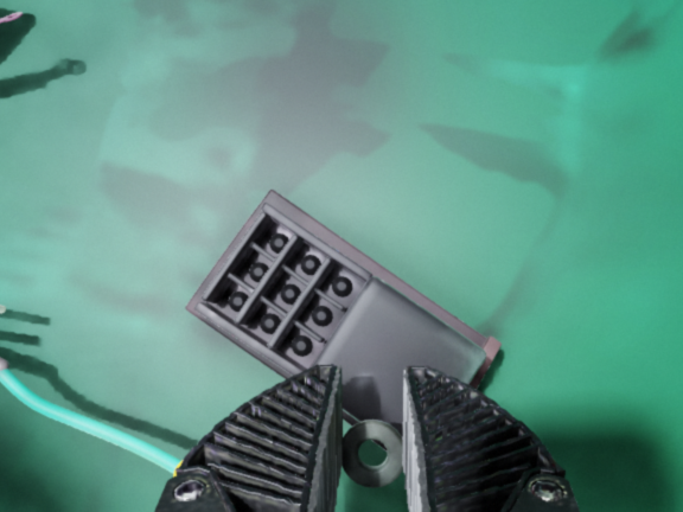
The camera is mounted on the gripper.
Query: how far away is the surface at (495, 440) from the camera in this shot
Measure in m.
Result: The depth is 0.124 m.
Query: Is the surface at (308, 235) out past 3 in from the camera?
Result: Yep.
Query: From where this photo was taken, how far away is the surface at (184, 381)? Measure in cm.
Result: Roughly 23.9 cm from the viewpoint.
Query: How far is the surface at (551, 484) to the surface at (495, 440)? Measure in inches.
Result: Close to 0.7 in.
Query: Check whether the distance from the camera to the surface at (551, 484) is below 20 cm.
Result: Yep.
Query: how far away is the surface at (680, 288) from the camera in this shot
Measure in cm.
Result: 23.1 cm, roughly.
